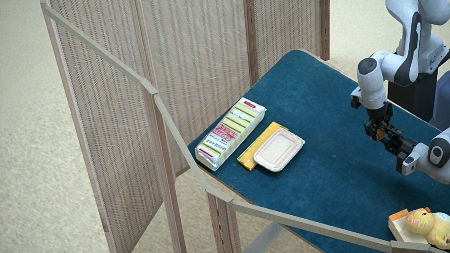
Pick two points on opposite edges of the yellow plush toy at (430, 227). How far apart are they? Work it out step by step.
Real span ≈ 10.9 cm
Endpoints: (425, 238), (438, 212)
Apparent span = √((438 - 425)² + (238 - 212)²) = 29 px
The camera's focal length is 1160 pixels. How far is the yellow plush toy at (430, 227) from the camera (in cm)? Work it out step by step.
Depth = focal length · real span / apparent span = 1160 · 10.9 / 29 = 436.0 cm
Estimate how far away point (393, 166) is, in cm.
439.1
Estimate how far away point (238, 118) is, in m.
4.491
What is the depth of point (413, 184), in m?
4.335
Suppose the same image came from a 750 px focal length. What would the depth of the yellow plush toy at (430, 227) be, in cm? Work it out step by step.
Depth = focal length · real span / apparent span = 750 · 10.9 / 29 = 281.9 cm
